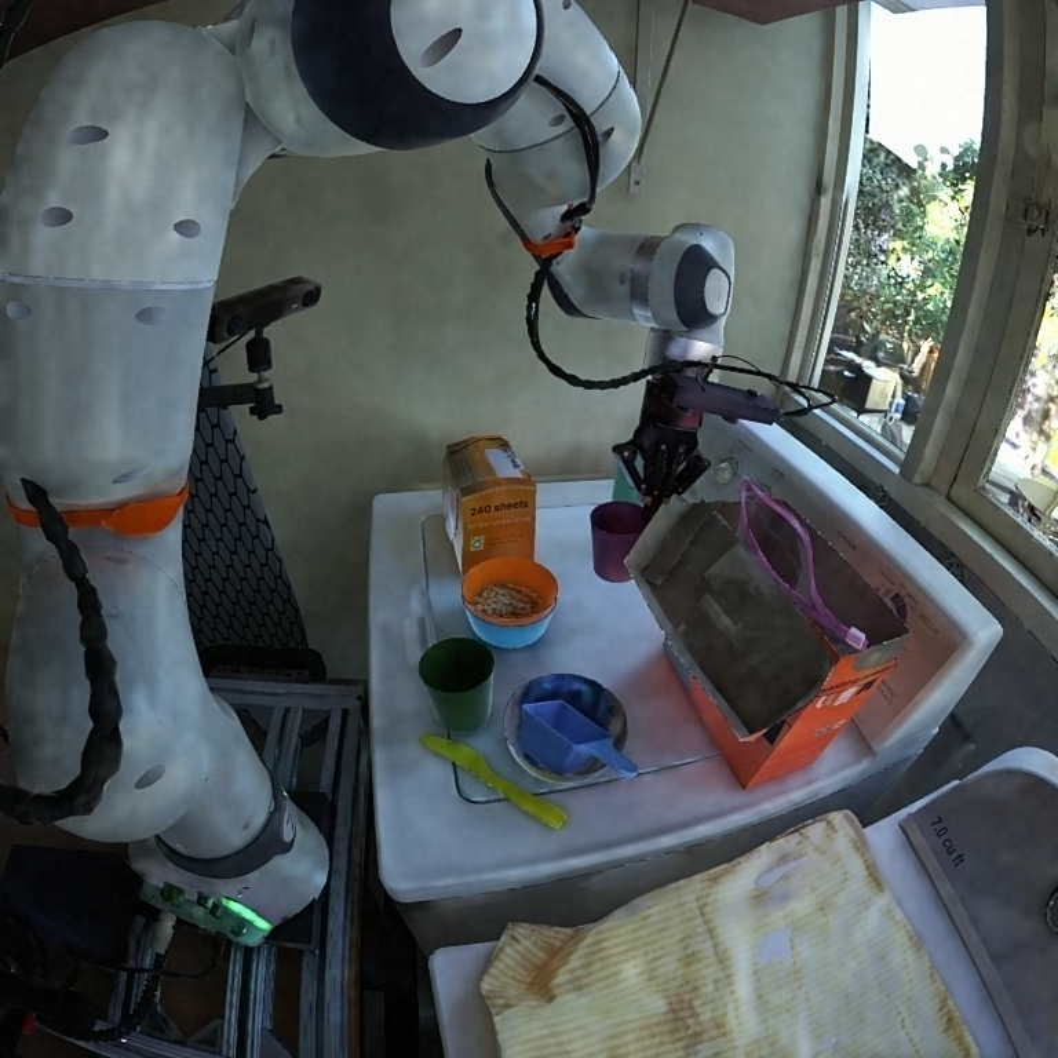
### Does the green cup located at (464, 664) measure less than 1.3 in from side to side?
No

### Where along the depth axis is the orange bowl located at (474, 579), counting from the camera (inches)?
27.3

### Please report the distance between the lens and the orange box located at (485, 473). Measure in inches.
30.1

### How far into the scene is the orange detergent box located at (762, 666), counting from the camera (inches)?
16.7

